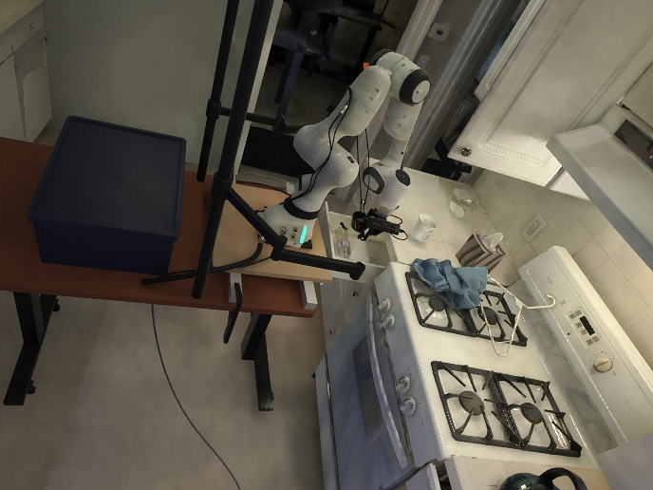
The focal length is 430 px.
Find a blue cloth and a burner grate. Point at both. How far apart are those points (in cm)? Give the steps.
Blue cloth: at (452, 278), depth ≈ 163.6 cm
Burner grate: at (435, 368), depth ≈ 137.5 cm
Offset across the image ≈ 32.0 cm
Depth offset = 163.6 − 137.5 = 26.1 cm
Straight-line distance = √(offset across the image² + depth offset²) = √(32.0² + 26.1²) = 41.3 cm
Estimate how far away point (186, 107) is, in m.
3.036
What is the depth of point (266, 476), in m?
1.904
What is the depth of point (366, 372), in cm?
166.3
